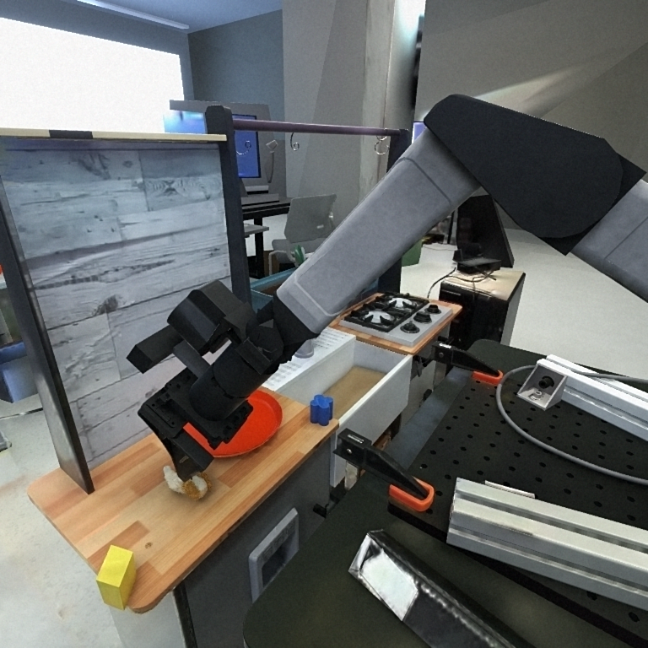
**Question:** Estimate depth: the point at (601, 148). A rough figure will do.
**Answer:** 0.23 metres

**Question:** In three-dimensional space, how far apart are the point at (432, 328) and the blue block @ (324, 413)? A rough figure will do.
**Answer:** 0.51 metres

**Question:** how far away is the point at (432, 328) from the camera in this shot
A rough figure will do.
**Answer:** 1.07 metres

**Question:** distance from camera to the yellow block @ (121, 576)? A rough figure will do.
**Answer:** 0.40 metres

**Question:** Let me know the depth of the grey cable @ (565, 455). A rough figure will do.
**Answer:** 0.42 metres

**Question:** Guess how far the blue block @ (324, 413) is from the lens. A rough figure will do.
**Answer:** 0.68 metres

